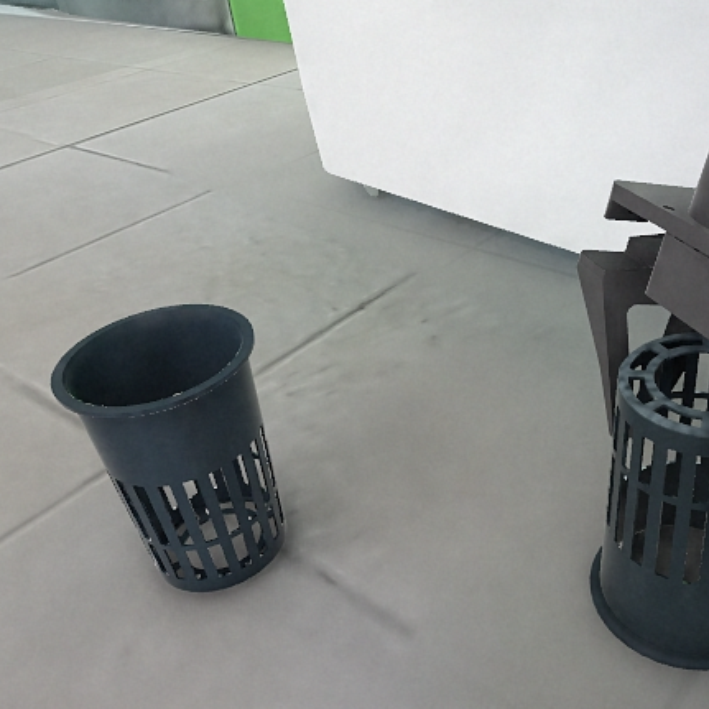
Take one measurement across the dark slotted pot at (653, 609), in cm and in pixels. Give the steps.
Real size ≈ 13.1 cm
Opposite edges: (685, 669), (691, 332)
Size in pixels = √((691 - 685)² + (669 - 332)²) = 337 px
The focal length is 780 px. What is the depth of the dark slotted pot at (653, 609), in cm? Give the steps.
Distance = focal length · real size / size in pixels = 780 · 13.1 / 337 = 30.3 cm
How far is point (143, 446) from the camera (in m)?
0.299
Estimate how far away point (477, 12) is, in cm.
50.1
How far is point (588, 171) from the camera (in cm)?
50.2
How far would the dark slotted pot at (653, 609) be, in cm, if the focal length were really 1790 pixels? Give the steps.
Distance = focal length · real size / size in pixels = 1790 · 13.1 / 337 = 69.6 cm
